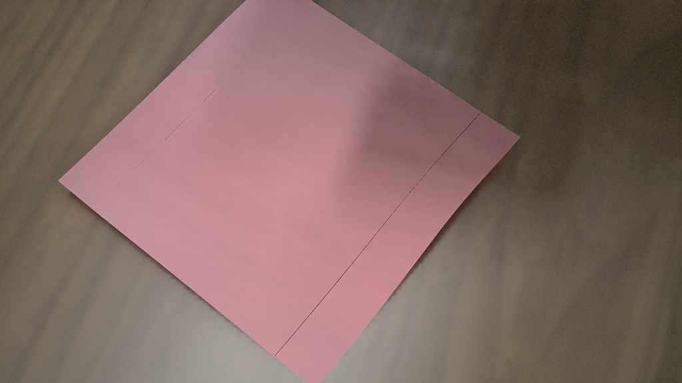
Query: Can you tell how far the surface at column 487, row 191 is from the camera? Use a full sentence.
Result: From the viewpoint of this photo, the surface at column 487, row 191 is 20.2 cm away.
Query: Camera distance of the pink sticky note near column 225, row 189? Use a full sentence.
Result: In this image, the depth of the pink sticky note near column 225, row 189 is roughly 20.3 cm.
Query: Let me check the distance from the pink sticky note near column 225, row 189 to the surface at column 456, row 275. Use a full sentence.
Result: The vector from the pink sticky note near column 225, row 189 to the surface at column 456, row 275 has a length of 5.6 cm.
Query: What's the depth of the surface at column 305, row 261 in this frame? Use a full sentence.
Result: Looking through the camera, the surface at column 305, row 261 is about 19.6 cm away.
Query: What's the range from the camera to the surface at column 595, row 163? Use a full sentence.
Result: The surface at column 595, row 163 lies at roughly 20.4 cm from the camera.
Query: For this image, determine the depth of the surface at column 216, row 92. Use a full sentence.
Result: The surface at column 216, row 92 has a depth from the camera of 21.5 cm.
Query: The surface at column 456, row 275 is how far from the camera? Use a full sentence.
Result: In camera coordinates, the surface at column 456, row 275 has a depth of 19.4 cm.
